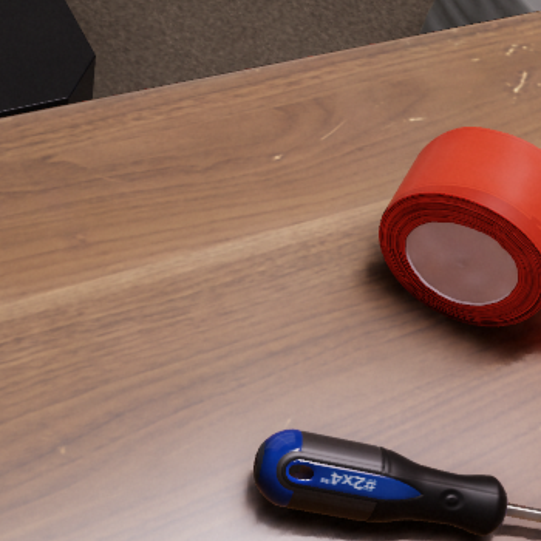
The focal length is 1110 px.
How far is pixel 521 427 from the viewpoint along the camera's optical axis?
21.02 inches

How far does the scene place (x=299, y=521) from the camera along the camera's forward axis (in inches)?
19.06

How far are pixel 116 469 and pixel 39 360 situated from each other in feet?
0.21

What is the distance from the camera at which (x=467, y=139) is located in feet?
1.72

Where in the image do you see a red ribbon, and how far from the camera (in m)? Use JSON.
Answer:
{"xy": [495, 258], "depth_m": 0.517}

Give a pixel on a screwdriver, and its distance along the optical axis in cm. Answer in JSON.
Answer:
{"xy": [398, 479], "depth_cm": 46.9}

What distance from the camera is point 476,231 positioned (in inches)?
20.07

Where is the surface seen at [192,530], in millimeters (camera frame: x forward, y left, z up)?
(473, 33, -111)

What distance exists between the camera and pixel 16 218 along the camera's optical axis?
0.55 meters

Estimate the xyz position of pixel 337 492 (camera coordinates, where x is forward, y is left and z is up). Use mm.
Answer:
(464, -28, -94)

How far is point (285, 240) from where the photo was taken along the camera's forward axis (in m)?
0.57

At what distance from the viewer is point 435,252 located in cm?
53.5

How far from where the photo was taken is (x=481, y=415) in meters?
0.53
